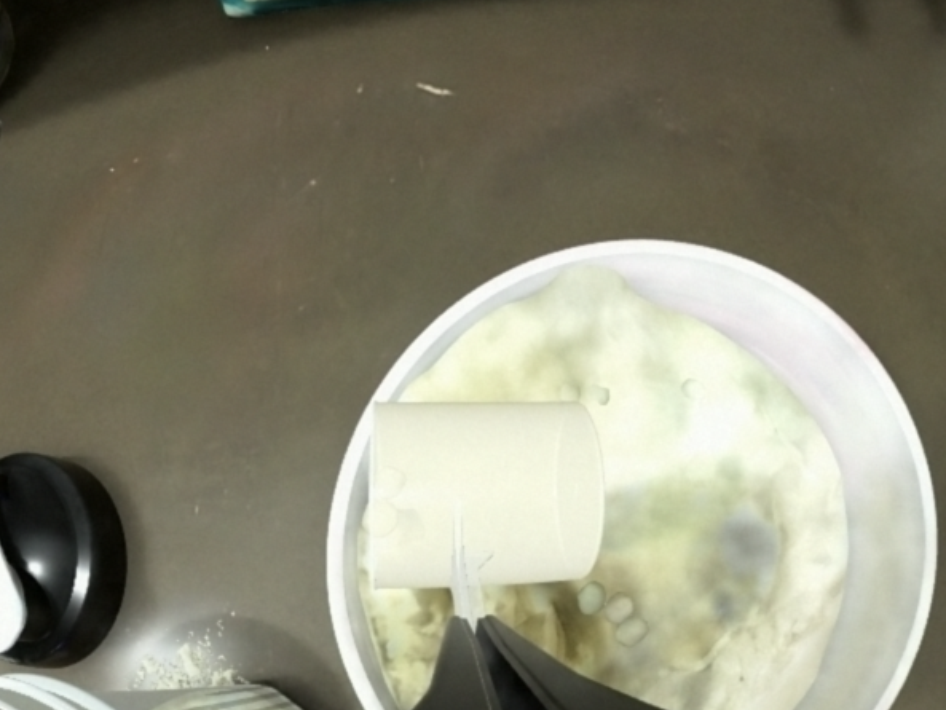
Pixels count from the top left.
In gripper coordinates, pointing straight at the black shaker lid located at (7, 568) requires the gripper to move down.
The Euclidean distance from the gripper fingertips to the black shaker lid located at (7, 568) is 0.18 m.
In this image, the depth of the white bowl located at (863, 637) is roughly 0.12 m.
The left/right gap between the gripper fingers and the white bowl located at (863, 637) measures 0.12 m right.
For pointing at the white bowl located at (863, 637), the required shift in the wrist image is down.
